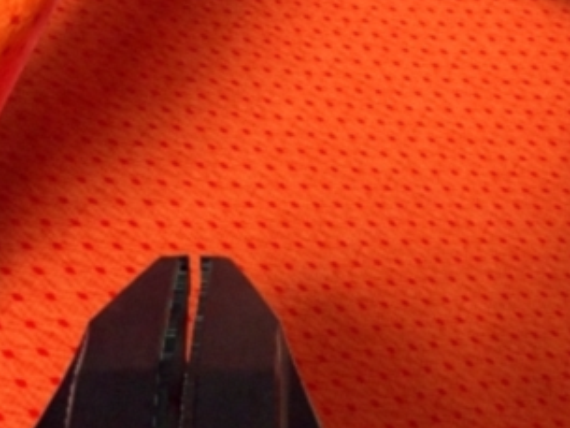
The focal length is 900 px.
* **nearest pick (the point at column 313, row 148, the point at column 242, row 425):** The point at column 242, row 425.
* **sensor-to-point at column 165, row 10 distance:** 18 cm.
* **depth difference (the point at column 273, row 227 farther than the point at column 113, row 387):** 8 cm.
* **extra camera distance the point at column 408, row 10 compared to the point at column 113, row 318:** 10 cm.
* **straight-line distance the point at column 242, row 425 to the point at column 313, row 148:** 10 cm.
